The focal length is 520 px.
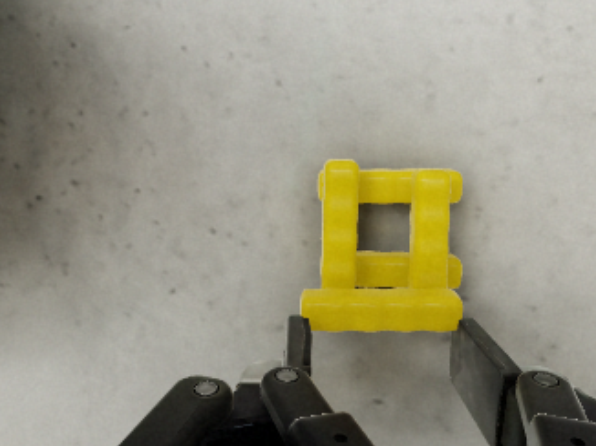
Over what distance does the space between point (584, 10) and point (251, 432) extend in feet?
0.565

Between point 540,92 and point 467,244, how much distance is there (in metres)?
0.060

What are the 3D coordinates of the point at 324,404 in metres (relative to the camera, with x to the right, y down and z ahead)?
(0.005, 0.037, 0.112)

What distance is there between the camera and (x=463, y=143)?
0.188 m

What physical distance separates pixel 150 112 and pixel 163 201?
0.033 meters

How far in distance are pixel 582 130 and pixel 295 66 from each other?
0.105 m

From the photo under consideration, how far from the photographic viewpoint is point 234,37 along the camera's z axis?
0.177m

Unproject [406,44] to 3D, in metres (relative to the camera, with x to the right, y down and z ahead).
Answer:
(0.038, -0.063, 0.179)

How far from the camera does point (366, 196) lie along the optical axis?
18.1cm

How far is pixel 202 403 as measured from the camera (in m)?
0.112

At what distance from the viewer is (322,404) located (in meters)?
0.112

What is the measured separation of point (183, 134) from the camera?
0.605 feet

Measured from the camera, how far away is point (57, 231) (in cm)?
19.2

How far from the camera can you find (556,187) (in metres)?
0.192

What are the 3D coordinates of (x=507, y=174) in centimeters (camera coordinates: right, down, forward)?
(7.5, -1.9, 19.1)

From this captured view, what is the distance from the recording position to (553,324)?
0.673ft
